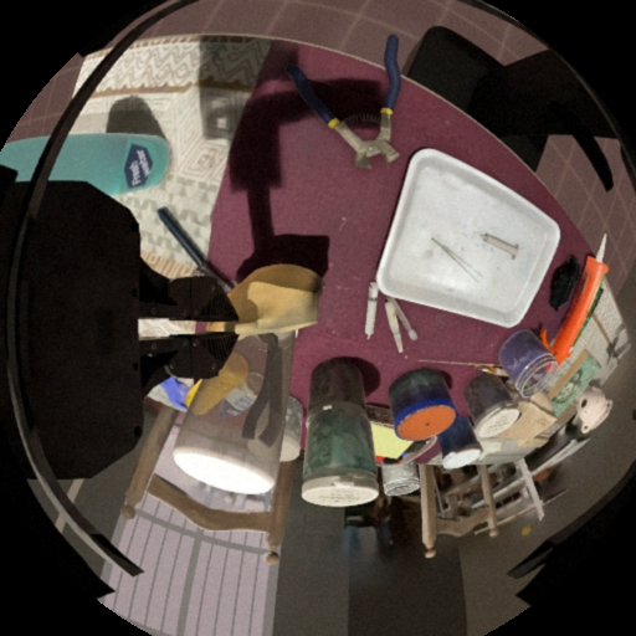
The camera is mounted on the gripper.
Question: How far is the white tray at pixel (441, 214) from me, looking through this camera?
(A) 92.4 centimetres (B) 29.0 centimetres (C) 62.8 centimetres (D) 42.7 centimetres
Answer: (B)

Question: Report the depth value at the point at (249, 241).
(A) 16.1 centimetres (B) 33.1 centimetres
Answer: (B)

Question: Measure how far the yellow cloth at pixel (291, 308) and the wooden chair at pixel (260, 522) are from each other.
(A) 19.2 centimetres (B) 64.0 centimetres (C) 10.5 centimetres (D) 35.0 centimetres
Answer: (B)

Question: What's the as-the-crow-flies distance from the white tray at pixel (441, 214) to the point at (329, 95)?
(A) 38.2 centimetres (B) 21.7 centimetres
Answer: (B)

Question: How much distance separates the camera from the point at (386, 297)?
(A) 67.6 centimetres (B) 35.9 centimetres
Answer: (B)

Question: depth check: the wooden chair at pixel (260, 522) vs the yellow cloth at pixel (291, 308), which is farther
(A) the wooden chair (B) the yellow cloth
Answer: (A)

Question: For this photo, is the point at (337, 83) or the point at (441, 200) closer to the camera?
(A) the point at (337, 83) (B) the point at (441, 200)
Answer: (A)

